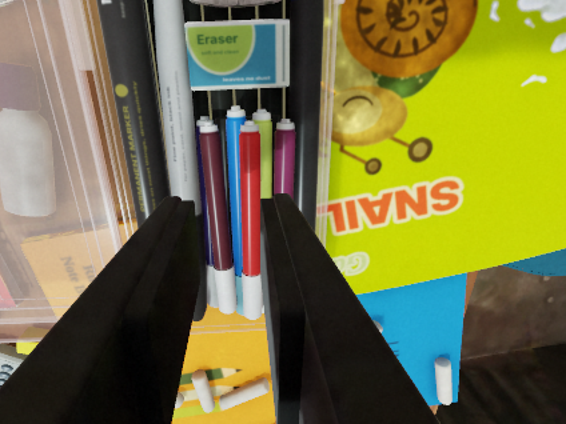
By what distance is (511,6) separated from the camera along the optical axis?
0.14m

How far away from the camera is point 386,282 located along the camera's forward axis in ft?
0.59

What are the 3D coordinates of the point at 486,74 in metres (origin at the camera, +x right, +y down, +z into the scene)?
(0.086, -0.060, 0.144)

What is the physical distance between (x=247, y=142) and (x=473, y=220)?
12.7 centimetres

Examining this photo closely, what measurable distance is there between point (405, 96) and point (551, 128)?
0.237 feet

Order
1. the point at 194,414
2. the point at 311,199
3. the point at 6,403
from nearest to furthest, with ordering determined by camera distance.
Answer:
1. the point at 6,403
2. the point at 311,199
3. the point at 194,414

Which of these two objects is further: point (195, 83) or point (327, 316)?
point (195, 83)

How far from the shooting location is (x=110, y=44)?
0.10 metres

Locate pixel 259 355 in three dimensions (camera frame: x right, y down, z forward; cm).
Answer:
(-1.6, 9.1, 20.0)

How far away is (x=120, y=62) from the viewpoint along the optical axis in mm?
99

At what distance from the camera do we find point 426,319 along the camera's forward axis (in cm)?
20.5

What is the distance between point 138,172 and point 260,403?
183 mm

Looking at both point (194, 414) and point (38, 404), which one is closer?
point (38, 404)

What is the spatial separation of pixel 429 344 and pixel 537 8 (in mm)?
184

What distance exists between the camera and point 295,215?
2.48 inches

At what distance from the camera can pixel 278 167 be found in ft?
0.40

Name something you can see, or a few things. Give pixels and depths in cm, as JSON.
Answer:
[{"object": "maroon felt pen", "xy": [220, 240], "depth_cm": 12.9}, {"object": "black pen", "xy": [309, 147], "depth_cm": 12.3}, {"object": "permanent marker", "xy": [128, 55], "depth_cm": 9.9}, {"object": "purple felt pen", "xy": [286, 183], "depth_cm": 12.3}]

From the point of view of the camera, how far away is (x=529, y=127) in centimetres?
15.6
